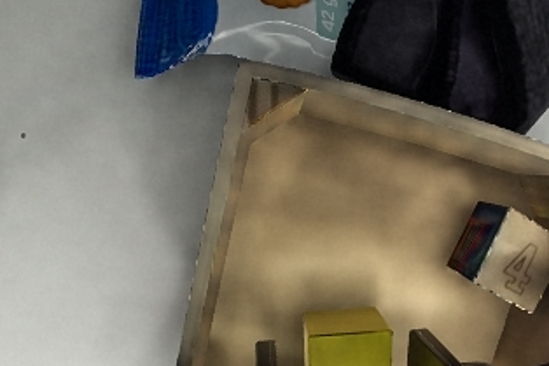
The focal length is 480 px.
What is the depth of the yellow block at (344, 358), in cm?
16.6
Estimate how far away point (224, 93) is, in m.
0.182
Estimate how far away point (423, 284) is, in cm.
18.3
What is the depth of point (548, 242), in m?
0.150
